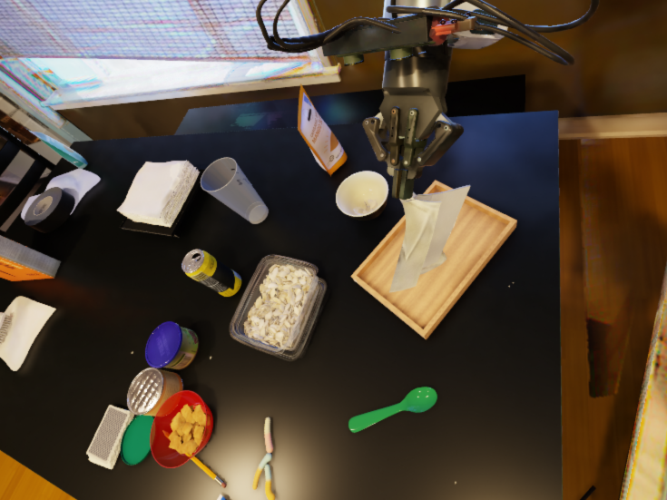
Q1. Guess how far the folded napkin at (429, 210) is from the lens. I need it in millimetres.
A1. 472 millimeters

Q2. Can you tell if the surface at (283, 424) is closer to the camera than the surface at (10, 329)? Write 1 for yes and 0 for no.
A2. 1

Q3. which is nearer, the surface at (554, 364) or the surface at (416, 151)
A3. the surface at (416, 151)

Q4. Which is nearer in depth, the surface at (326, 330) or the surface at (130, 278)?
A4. the surface at (326, 330)

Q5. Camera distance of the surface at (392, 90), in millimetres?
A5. 393 millimeters

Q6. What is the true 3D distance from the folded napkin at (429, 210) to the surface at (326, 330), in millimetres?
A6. 349 millimeters

